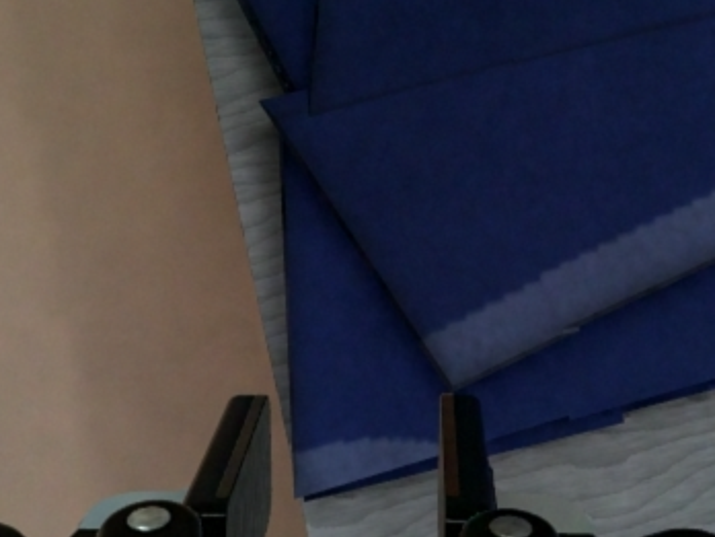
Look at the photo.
Input: What is the depth value of the point at <220, 159>?
a. 7.5 inches
b. 4.3 inches
c. 13.2 inches
d. 2.4 inches
Output: c. 13.2 inches
Input: Camera-wise, the point at <124, 468> or the point at <689, 46>, which is closer?
a. the point at <124, 468>
b. the point at <689, 46>
Output: b. the point at <689, 46>
Input: Which is closest to the camera between the point at <48, 241> and the point at <385, 9>?
a. the point at <48, 241>
b. the point at <385, 9>
Output: b. the point at <385, 9>
Input: What's the straight distance from the point at <124, 468> over to the point at <48, 241>?
a. 3.0 inches
b. 1.5 inches
Output: a. 3.0 inches
Input: Quick check: how far is the point at <220, 159> from the point at <385, 9>?
a. 2.1 inches
b. 0.5 inches
c. 1.1 inches
d. 4.2 inches
Output: d. 4.2 inches
Input: Compute the depth of the point at <549, 311> in camera coordinates.
a. 9.2 inches
b. 15.2 inches
Output: a. 9.2 inches
Input: Range to the point at <471, 19>?
a. 3.8 inches
b. 6.1 inches
c. 9.7 inches
d. 2.4 inches
Output: c. 9.7 inches
Input: Measure how far the point at <689, 46> and the point at <549, 311> are from each other.
a. 3.0 inches
b. 1.5 inches
Output: a. 3.0 inches
